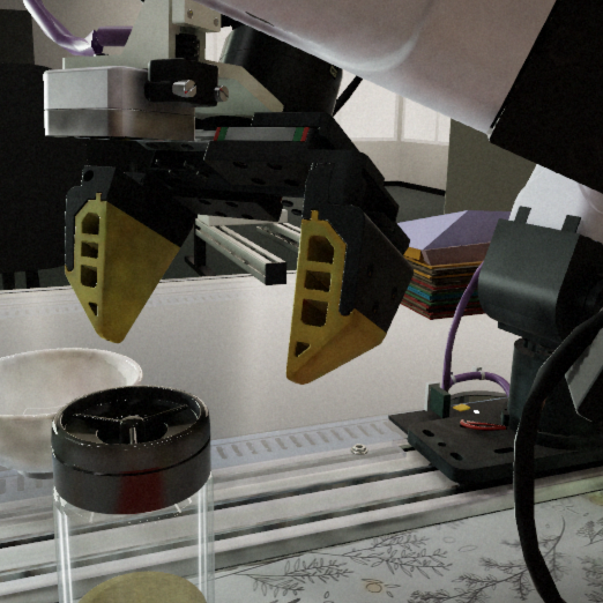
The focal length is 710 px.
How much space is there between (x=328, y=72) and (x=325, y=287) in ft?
0.33

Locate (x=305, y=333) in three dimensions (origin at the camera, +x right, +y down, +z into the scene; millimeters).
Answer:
(1, 12, 267)

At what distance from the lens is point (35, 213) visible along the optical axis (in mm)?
1925

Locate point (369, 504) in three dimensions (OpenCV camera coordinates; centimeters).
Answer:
(4.1, 12.4, 44.2)

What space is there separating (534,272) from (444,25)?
0.36 metres

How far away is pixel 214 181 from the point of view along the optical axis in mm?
324

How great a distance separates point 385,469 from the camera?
0.48 m

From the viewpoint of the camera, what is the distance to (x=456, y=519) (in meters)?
0.45

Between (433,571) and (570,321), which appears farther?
(570,321)

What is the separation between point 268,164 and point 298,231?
90.8 cm

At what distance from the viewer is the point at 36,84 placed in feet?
6.22

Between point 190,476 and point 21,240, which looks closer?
point 190,476

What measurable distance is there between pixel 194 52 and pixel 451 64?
0.15 metres

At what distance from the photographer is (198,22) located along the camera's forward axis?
23.1cm

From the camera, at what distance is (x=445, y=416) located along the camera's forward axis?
1.740 ft

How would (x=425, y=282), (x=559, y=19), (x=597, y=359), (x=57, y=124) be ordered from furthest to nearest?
(x=425, y=282) > (x=57, y=124) > (x=597, y=359) > (x=559, y=19)

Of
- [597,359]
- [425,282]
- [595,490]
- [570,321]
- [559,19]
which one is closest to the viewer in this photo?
[559,19]

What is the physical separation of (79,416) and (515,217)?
0.32m

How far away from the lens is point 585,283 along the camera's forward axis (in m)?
0.44

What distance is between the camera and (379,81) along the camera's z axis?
0.396 feet

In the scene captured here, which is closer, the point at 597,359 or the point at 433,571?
the point at 597,359

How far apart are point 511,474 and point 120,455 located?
0.994ft

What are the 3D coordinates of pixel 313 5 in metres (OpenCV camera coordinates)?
(0.002, -0.050, 0.118)
